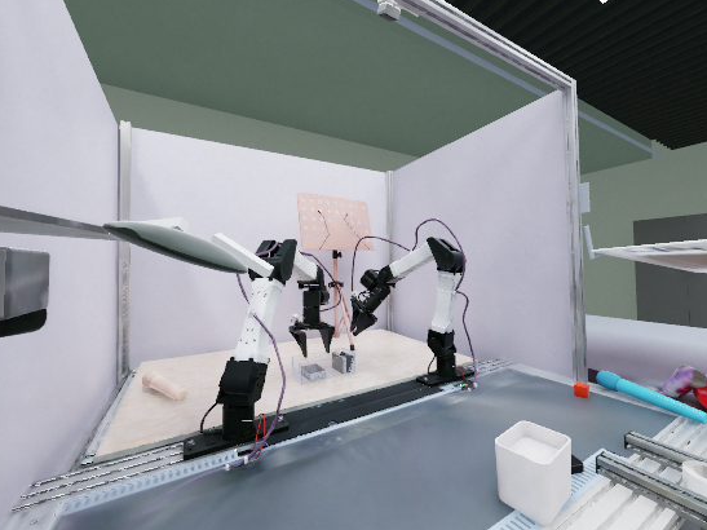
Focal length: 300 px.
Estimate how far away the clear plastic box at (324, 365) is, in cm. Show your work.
Physical span: about 20.9 cm
Edge pixels: (292, 371), (355, 360)
Span in pixels = sqrt((355 - 292)^2 + (371 - 360)^2) = 64 px
Distance = focal length * physical span / span in pixels = 300 * 20.9 / 64 = 98.0 cm
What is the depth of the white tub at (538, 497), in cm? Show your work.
Physical span: about 11.1 cm
Edge pixels: (497, 473), (570, 473)
Span in pixels = 570 - 497 = 73 px
Distance = focal length * physical span / span in pixels = 300 * 11.1 / 73 = 45.6 cm
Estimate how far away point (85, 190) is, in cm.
79.1
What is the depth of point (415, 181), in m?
1.626
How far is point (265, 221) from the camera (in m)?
1.461
